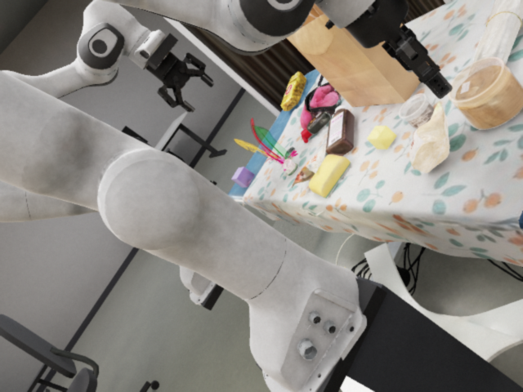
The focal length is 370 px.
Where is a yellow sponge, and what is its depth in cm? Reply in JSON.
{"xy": [331, 162], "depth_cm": 82.9}
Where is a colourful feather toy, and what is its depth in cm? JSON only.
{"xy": [265, 137], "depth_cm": 99.4}
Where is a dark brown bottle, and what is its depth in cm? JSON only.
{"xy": [341, 121], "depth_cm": 88.7}
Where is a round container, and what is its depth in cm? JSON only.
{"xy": [486, 118], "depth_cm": 54.3}
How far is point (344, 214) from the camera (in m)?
0.76
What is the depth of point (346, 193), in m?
0.76
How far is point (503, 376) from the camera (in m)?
0.68
